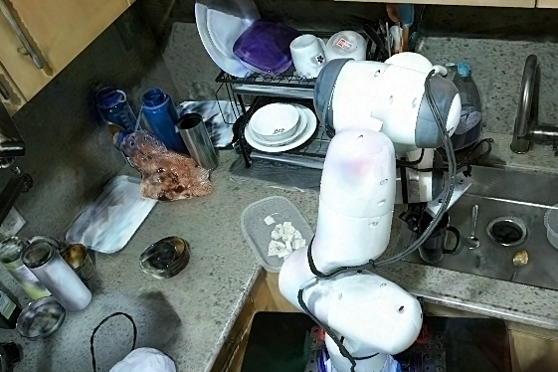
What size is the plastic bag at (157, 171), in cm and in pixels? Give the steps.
True span ≈ 25.5 cm
Endpoints: (123, 148), (195, 197)
Span in pixels = sqrt((195 - 123)^2 + (197 - 148)^2) = 87 px
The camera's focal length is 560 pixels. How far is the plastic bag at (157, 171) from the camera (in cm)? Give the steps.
Depth = focal length * true span / span in pixels = 560 * 25.5 / 87 = 164.1 cm
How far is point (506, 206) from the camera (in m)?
1.66
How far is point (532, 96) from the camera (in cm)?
152.4
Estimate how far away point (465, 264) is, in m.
1.54
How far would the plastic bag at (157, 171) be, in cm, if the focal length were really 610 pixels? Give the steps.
Depth = focal length * true span / span in pixels = 610 * 25.5 / 87 = 178.8 cm
